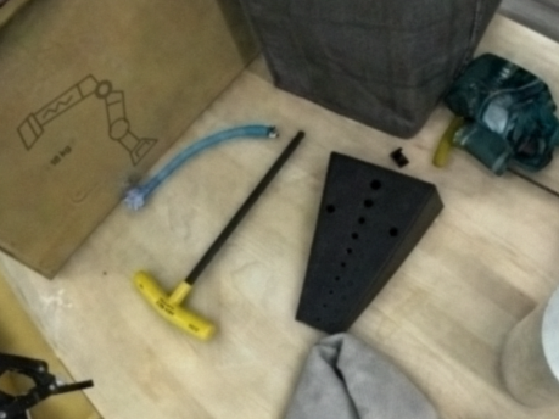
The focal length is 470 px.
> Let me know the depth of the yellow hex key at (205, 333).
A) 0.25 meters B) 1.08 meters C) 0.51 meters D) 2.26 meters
C)
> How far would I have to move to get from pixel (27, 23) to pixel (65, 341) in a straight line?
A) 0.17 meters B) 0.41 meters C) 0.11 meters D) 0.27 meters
B)
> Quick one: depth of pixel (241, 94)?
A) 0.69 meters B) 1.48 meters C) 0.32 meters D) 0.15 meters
A)
